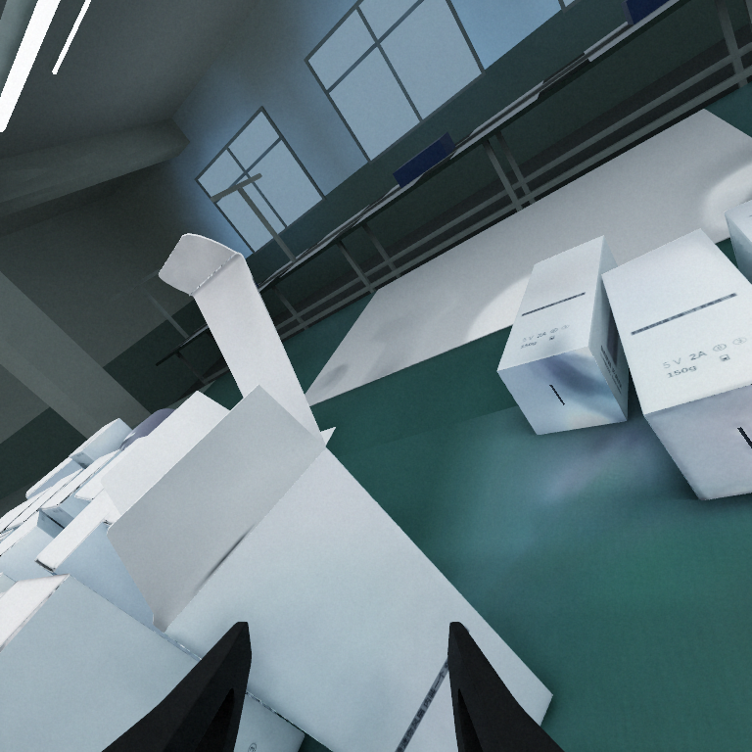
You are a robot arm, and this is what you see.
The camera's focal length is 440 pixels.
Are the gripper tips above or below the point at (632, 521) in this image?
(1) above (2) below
(2) below
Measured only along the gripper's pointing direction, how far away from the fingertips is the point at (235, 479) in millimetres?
19 millimetres
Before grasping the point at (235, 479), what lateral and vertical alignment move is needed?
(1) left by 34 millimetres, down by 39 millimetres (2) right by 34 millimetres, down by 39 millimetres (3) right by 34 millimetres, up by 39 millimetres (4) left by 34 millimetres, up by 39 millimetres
(4) left by 34 millimetres, up by 39 millimetres
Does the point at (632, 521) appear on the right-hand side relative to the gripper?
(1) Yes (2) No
(1) Yes
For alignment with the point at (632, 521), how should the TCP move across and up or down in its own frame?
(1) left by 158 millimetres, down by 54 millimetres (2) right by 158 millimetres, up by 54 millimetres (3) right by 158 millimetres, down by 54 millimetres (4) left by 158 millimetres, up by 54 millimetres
(3) right by 158 millimetres, down by 54 millimetres
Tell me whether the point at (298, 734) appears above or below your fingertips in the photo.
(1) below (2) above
(1) below
